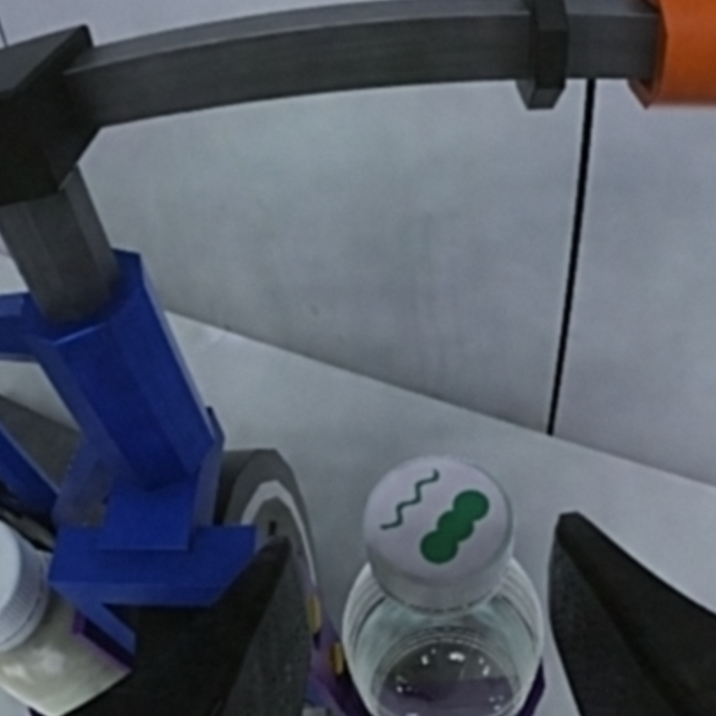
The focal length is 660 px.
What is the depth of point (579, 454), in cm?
40.1
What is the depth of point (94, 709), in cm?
6.0
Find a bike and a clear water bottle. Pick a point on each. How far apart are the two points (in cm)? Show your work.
Bike: pixel (185, 526), depth ≈ 14.3 cm
Clear water bottle: pixel (460, 609), depth ≈ 13.0 cm
Gap in the image plane ≈ 6.4 cm
Depth gap = 14.3 − 13.0 = 1.3 cm
Straight-line distance = √(gap in the image plane² + depth gap²) = √(6.4² + 1.3²) = 6.5 cm
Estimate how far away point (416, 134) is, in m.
0.30
